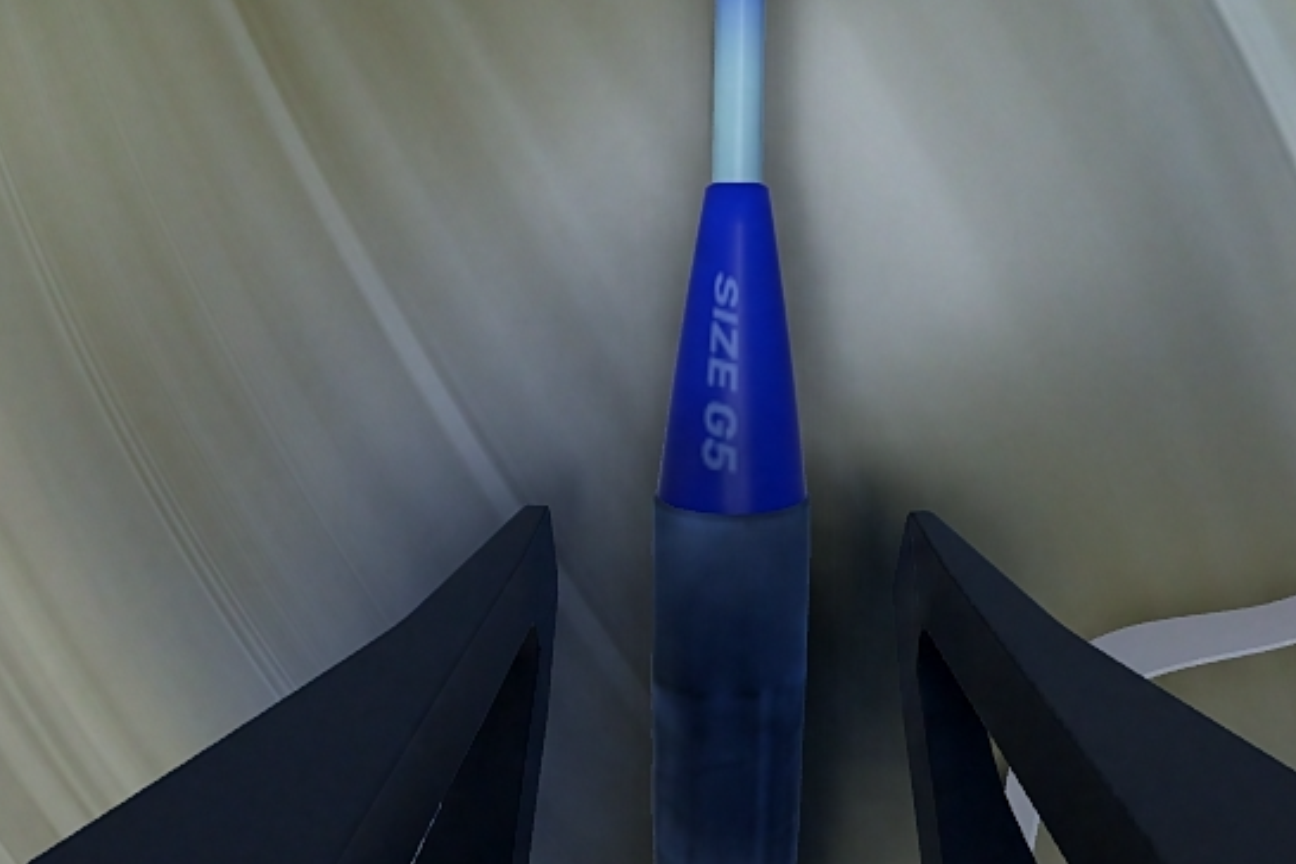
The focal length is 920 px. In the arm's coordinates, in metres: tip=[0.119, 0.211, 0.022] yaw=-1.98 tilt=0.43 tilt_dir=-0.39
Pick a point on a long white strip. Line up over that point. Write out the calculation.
Long white strip: at (1147, 658)
Going straight down, the gripper lands at: (727, 526)
Offset right in the image ≈ 0.069 m
Offset up in the image ≈ -0.027 m
Image right, in the arm's axes = (cos(yaw), sin(yaw)) = (cos(-1.98), sin(-1.98)) = (-0.398, -0.917)
Image up, in the arm's axes = (-sin(yaw), cos(yaw)) = (0.917, -0.398)
Move = offset right · image right + offset up · image up = 0.069 · (-0.398, -0.917) + (-0.027) · (0.917, -0.398) = (-0.052, -0.053) m
Goal = tip + move = (0.119, 0.211) + (-0.052, -0.053) = (0.067, 0.158) m
Length of the move = √((-0.052)² + (-0.053)²) = 0.074 m
Lined up already (within 0.02 m)? 0.074 ≥ 0.02, so no
